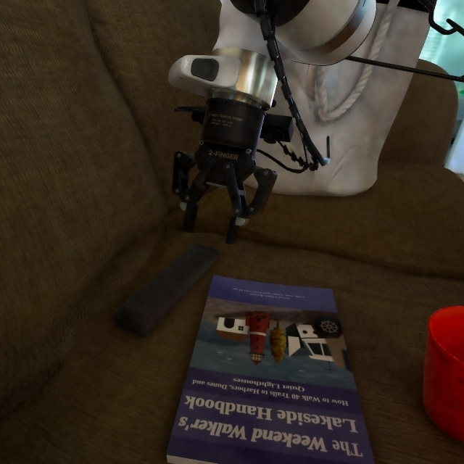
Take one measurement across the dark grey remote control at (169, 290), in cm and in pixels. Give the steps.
Physical span ≈ 4.4 cm
Edge pixels: (155, 276), (179, 300)
Span in the image = √((179 − 155)² + (300 − 276)²) = 34 px
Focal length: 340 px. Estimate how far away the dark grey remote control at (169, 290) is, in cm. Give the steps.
Depth = focal length × physical span / span in the image = 340 × 4.4 / 34 = 44.0 cm
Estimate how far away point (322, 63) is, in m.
0.38
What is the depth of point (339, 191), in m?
0.69
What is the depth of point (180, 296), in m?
0.42
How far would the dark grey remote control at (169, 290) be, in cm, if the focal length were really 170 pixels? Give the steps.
Depth = focal length × physical span / span in the image = 170 × 4.4 / 34 = 22.0 cm
